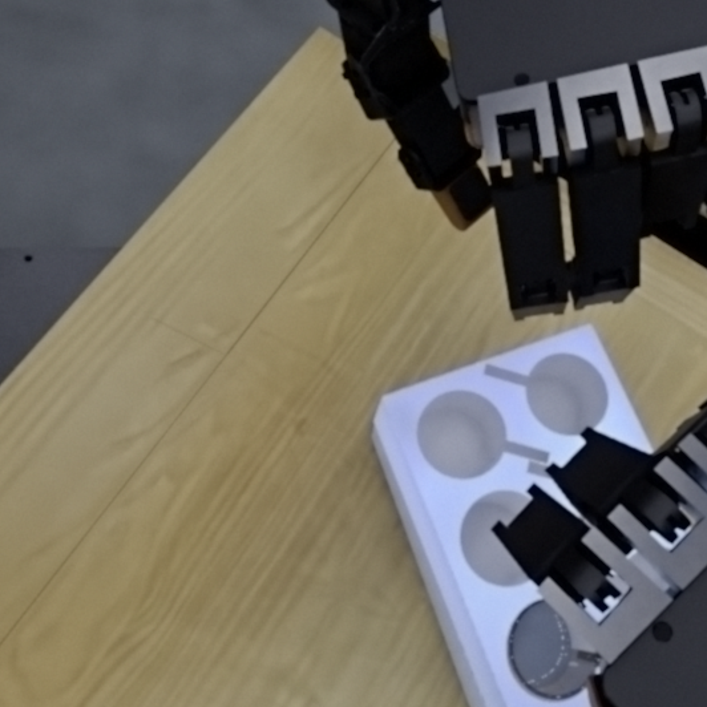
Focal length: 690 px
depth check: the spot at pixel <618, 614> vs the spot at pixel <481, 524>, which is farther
The spot at pixel <481, 524>
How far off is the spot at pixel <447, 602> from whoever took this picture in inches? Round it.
17 in
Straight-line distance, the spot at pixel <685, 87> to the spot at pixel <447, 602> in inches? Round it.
13 in
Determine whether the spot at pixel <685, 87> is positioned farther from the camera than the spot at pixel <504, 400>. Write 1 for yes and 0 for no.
0
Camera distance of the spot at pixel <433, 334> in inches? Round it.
22 in
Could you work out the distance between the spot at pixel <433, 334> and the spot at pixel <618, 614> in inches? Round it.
15 in
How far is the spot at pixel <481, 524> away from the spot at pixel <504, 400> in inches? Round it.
3 in
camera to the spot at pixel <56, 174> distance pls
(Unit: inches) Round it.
57 in
